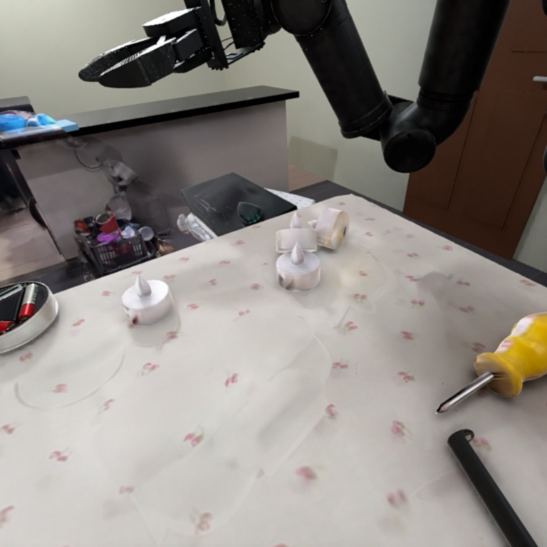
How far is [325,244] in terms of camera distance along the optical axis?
12.80 inches

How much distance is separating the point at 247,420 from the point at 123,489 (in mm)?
68

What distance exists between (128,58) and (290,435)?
406mm

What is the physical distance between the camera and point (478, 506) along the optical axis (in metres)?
0.153

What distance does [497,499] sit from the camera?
14.4 cm

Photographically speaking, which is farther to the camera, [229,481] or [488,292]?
[488,292]

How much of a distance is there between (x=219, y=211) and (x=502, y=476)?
111.2cm

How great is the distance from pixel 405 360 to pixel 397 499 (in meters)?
0.084

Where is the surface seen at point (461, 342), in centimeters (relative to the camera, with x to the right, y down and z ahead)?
(12.4, 4.6, 22.9)

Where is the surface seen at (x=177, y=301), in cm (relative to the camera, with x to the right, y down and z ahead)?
(-8.0, 2.3, 28.6)

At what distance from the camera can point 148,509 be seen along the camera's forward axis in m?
0.162

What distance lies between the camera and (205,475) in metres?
0.172

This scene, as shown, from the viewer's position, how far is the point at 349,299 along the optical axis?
0.892 ft

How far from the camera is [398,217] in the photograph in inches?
14.81

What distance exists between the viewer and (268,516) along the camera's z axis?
0.156m

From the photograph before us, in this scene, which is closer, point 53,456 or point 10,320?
point 53,456

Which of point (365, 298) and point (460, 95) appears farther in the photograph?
point (460, 95)
